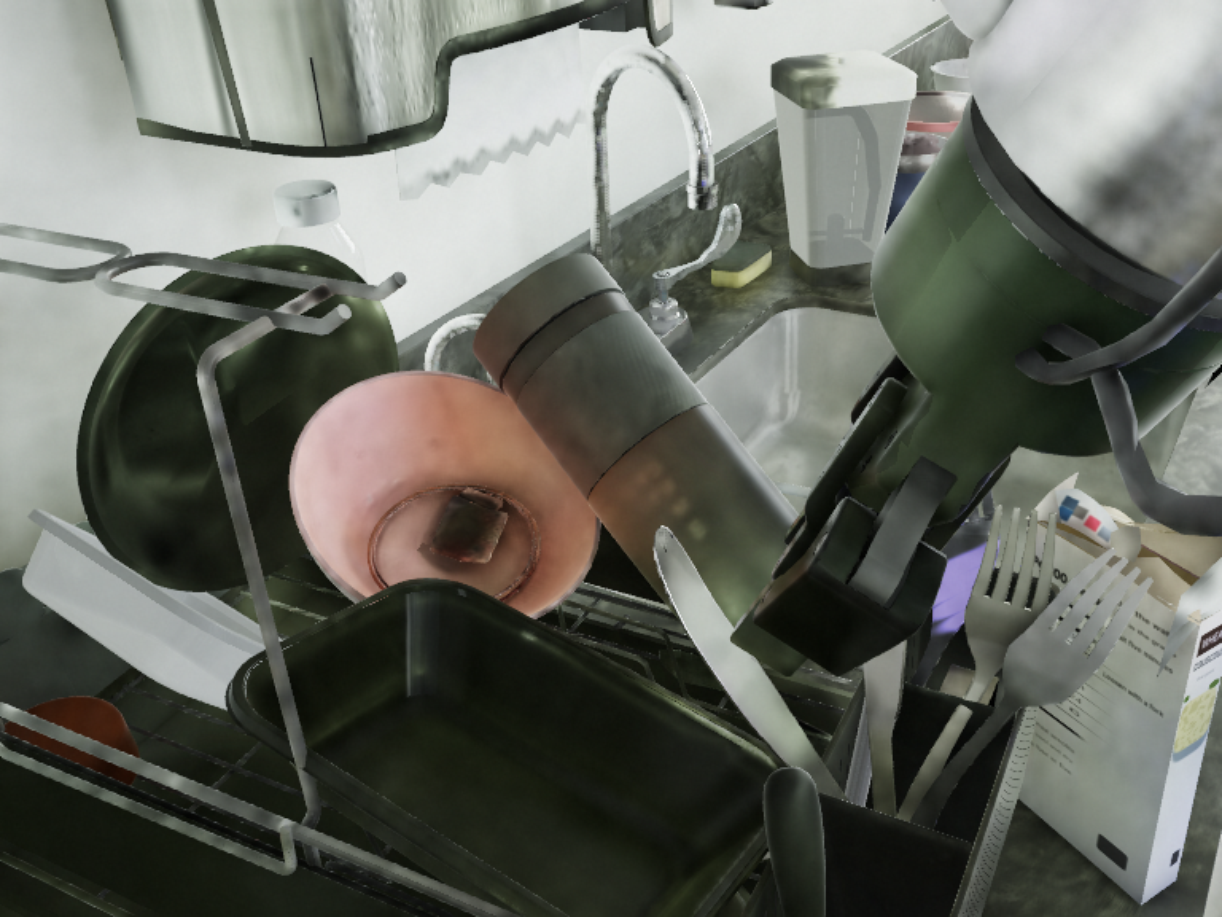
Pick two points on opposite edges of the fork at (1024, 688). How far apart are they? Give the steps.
Actual span ≈ 12.4 cm
Opposite edges: (918, 805), (1137, 566)
Span in the image = √((1137 − 918)² + (805 − 566)²) = 324 px
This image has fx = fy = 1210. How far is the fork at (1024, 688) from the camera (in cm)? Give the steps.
Distance from the camera = focal length × actual span / span in the image = 1210 × 12.4 / 324 = 46.3 cm
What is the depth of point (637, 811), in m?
0.48
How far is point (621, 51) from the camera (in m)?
0.90
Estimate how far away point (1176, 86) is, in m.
0.19
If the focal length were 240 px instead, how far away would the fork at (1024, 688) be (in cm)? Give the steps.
Distance from the camera = focal length × actual span / span in the image = 240 × 12.4 / 324 = 9.2 cm
